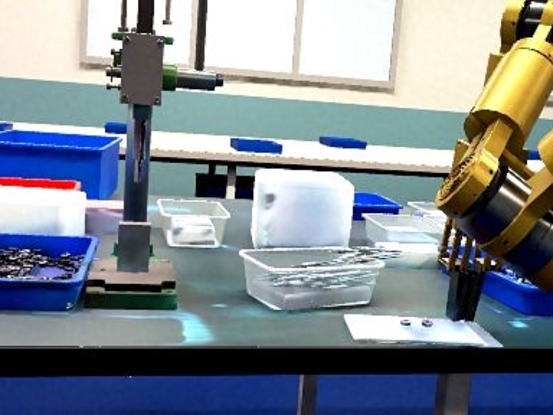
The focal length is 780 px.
For this photo, is the surface at column 81, row 293 or the small translucent tub seen at column 179, row 221 closer to the camera?
The surface at column 81, row 293

Give the depth of the surface at column 452, row 405 relative to the camera. I need it in millimeters.
1145mm

From the camera, how far is the white sheet seen at column 458, row 330 (millimeters)?
1011mm

What is the Euclidean distance between the white sheet seen at column 458, row 330 and the surface at column 452, row 405 (millimeters)?
190mm

Compare the depth of the surface at column 458, row 333 and the surface at column 101, row 229. Which is farther?
The surface at column 101, row 229

Tell me the distance from the viewpoint to the surface at column 150, row 71. I need it in millimeters.
1044mm

